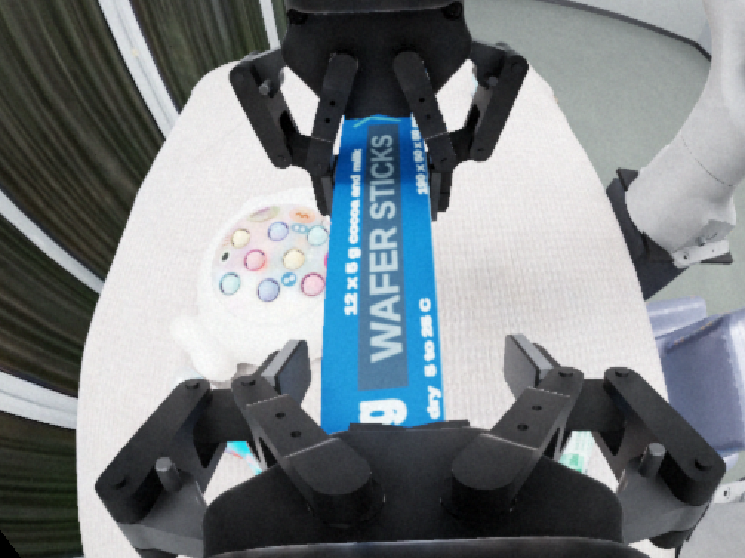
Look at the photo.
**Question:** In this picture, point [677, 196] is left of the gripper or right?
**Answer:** Right

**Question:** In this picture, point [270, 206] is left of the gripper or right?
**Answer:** Left

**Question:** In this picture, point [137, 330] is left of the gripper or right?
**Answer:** Left

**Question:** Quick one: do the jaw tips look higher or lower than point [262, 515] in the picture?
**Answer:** Higher

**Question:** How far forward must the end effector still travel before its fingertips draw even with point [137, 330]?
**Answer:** 0.179 meters

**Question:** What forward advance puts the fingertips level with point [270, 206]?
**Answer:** 0.233 meters

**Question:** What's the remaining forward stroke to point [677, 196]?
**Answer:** 0.207 meters

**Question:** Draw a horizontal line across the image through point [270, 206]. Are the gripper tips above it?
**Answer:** No

